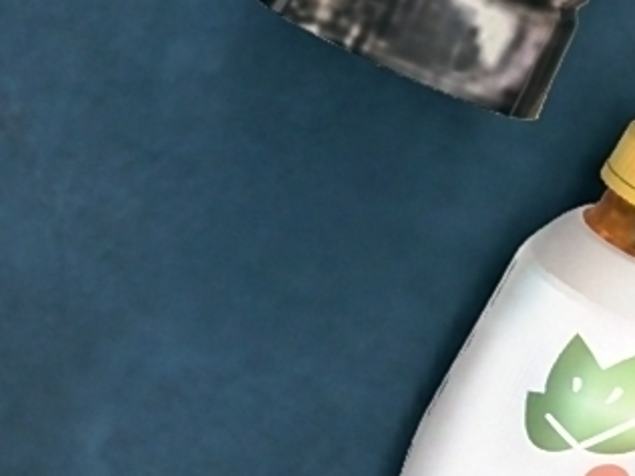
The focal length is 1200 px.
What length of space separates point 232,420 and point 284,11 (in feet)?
0.505

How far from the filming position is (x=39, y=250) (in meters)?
0.339

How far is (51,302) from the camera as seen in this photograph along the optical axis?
34.5 centimetres

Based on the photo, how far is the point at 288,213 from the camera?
0.333m

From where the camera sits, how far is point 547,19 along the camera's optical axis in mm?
244

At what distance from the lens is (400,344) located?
34.8 centimetres

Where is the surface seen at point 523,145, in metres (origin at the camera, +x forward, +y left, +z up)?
(0.325, -0.054, 0.025)

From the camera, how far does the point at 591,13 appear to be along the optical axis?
1.021ft

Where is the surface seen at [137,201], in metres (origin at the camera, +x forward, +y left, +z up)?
(0.333, 0.050, 0.010)

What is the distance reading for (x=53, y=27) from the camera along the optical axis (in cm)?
31.4

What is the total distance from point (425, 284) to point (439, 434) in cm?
4.6

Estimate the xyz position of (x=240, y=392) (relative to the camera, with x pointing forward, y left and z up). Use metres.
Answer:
(0.355, 0.023, -0.045)

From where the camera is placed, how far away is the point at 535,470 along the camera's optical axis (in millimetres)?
295

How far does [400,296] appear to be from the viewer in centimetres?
34.2
